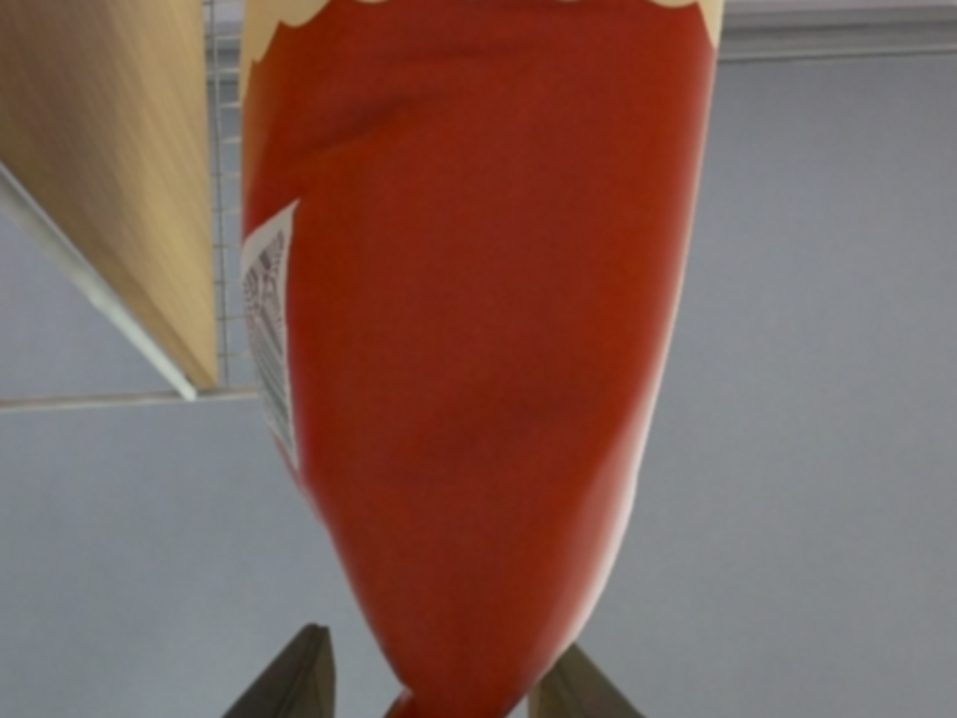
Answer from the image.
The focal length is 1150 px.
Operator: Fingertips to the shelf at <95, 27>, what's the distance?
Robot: 16.1 cm.
